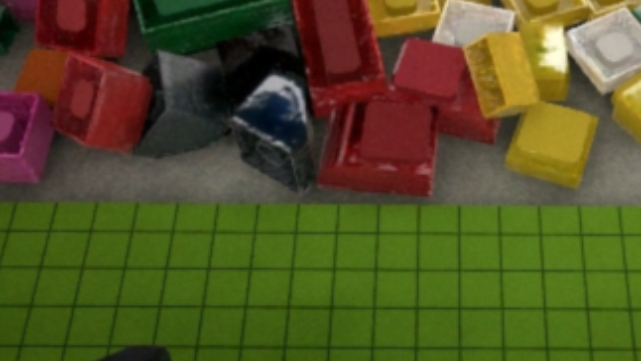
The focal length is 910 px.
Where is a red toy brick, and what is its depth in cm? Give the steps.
Location: (84, 10)
Edge pixels: (37, 9), (128, 22)
Size in the image = √((128 - 37)² + (22 - 9)²) = 92 px
Actual size ≈ 3.8 cm
Depth = focal length · actual size / size in the image = 910 · 3.8 / 92 = 37.6 cm
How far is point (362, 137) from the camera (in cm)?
36.4
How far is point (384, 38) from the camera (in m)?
0.42
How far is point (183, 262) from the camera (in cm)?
35.3
